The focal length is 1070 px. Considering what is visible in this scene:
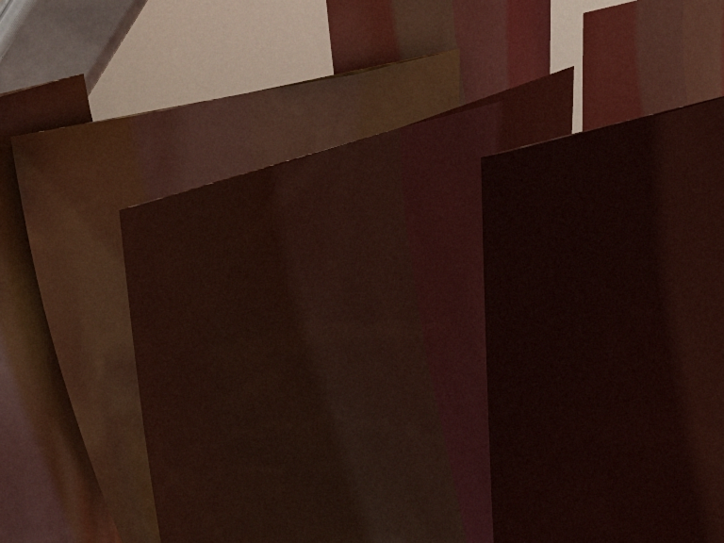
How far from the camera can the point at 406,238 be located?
209 mm

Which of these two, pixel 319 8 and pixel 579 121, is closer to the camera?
pixel 579 121

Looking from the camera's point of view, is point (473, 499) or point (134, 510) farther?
point (134, 510)

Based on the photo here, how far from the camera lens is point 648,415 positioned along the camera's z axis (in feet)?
0.431

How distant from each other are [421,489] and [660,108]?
5.33 inches

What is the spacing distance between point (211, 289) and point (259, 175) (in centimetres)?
2.1

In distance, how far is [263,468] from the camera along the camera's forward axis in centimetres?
18.7

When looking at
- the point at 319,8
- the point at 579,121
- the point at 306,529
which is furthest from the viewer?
the point at 319,8

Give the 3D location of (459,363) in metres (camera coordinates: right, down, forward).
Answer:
(0.020, 0.019, 0.222)

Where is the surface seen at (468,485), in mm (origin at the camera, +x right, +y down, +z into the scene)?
(22, 45, 222)

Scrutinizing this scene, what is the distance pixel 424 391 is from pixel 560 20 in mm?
1289

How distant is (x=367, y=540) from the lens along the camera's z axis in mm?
202

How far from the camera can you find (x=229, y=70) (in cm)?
191.3

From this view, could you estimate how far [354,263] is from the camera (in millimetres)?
198

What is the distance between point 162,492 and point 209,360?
23 mm

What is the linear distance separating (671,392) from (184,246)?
77mm

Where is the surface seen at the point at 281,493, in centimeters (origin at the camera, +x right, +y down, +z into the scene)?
(-1.4, 4.0, 19.0)

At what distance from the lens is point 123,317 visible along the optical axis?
282mm

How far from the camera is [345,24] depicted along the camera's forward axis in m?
0.327

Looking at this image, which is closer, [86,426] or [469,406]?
[469,406]

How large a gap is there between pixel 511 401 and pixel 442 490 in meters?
0.103

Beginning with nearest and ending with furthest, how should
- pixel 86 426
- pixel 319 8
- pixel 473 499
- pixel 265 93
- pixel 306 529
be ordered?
pixel 306 529 < pixel 473 499 < pixel 86 426 < pixel 265 93 < pixel 319 8

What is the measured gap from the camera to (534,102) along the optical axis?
0.239 meters
